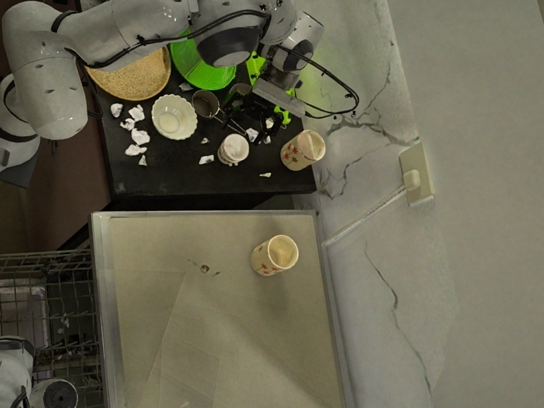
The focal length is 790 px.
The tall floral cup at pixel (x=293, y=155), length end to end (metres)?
0.12
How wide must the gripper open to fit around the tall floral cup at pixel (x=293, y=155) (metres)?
0.08
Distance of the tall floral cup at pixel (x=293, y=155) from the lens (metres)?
2.01
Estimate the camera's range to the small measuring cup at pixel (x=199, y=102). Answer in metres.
1.98
